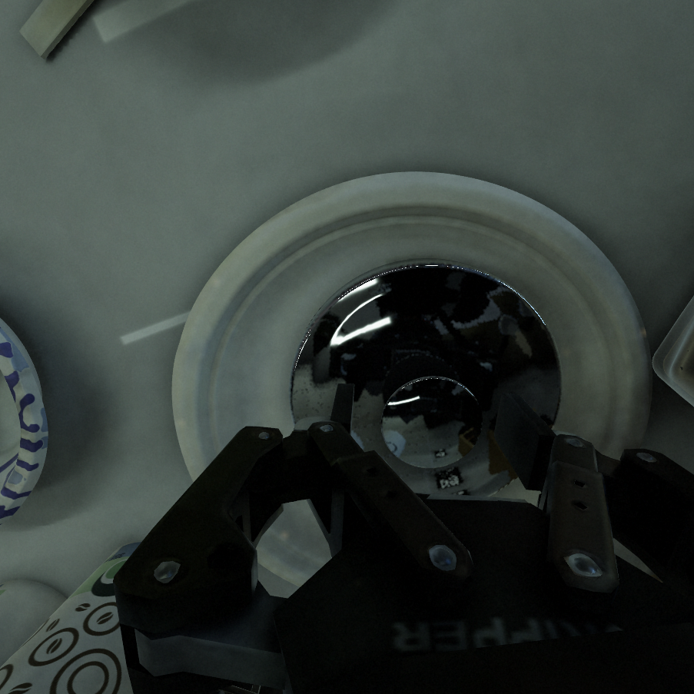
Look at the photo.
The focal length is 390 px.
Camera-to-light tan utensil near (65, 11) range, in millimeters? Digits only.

158

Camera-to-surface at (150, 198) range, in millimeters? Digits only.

179

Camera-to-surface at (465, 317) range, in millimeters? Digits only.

165

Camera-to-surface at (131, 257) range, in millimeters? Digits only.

187

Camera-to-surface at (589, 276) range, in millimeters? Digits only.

156

